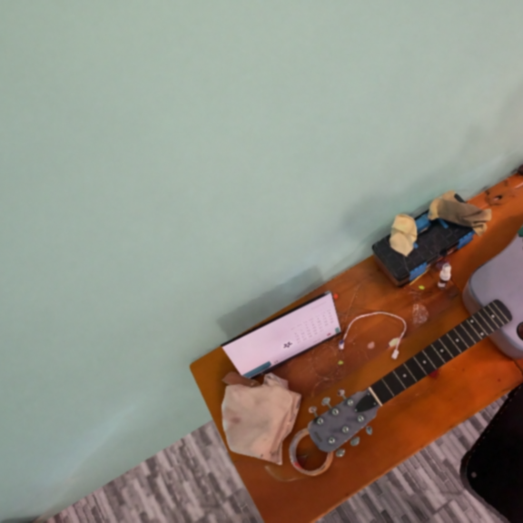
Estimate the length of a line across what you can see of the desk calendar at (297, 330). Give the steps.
True span: about 25.6 cm
Edge pixels: (233, 363), (336, 312)
Apparent span = sqrt((336 - 233)^2 + (363 - 312)^2) = 115 px
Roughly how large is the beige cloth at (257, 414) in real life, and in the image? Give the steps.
True span: about 17.9 cm
Edge pixels: (246, 454), (269, 373)
Apparent span = sqrt((269 - 246)^2 + (454 - 373)^2) = 84 px
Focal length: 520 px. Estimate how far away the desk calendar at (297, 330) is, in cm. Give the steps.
Distance = focal length * true span / apparent span = 520 * 25.6 / 115 = 115.8 cm
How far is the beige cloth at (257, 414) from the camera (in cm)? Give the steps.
Distance = focal length * true span / apparent span = 520 * 17.9 / 84 = 110.8 cm
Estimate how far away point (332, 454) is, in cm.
116.1
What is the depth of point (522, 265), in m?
1.219
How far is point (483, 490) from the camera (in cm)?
136.8
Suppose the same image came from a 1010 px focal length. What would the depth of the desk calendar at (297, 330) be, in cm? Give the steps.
Distance = focal length * true span / apparent span = 1010 * 25.6 / 115 = 224.8 cm
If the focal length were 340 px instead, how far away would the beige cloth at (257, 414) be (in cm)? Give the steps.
Distance = focal length * true span / apparent span = 340 * 17.9 / 84 = 72.5 cm
